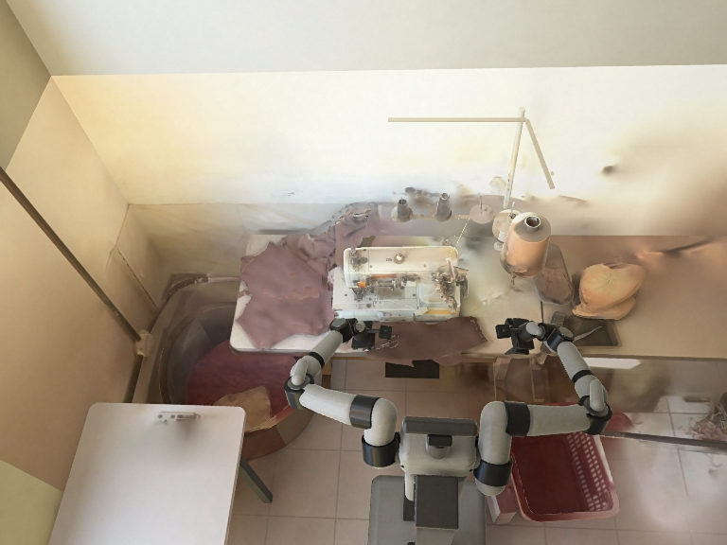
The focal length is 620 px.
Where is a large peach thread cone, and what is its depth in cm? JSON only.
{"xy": [524, 234], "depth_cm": 200.7}
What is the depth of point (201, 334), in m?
3.001
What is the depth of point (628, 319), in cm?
226.8
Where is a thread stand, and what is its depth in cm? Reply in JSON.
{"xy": [505, 119], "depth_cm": 190.8}
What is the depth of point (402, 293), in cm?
225.9
